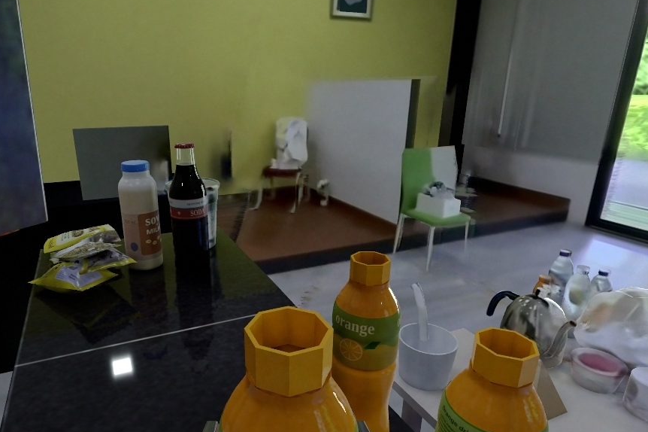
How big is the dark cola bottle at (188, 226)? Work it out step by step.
Physical size ≈ 18.4 cm
Endpoints: (185, 149), (191, 273)
Size in the image = √((191 − 185)² + (273 − 149)²) = 124 px
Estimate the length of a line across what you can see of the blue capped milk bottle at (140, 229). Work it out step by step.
Physical size ≈ 14.9 cm
Endpoints: (135, 172), (144, 270)
Size in the image = √((144 − 135)² + (270 − 172)²) = 98 px
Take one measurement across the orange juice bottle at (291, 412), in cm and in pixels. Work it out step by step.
Physical size ≈ 4.2 cm
Endpoints: (222, 412), (353, 412)
Size in the image = 353 − 222 = 131 px
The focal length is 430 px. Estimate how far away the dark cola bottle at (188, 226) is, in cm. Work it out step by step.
Depth = focal length × physical size ÷ size in the image = 430 × 18.4 ÷ 124 = 63.8 cm
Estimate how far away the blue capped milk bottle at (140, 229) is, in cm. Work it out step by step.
Depth = focal length × physical size ÷ size in the image = 430 × 14.9 ÷ 98 = 65.4 cm
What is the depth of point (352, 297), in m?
0.288
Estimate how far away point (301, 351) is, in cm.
12.0
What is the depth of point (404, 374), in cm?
106.3
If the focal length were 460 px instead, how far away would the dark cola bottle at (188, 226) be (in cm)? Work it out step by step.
Depth = focal length × physical size ÷ size in the image = 460 × 18.4 ÷ 124 = 68.3 cm
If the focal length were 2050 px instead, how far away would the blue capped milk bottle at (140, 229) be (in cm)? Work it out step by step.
Depth = focal length × physical size ÷ size in the image = 2050 × 14.9 ÷ 98 = 311.7 cm
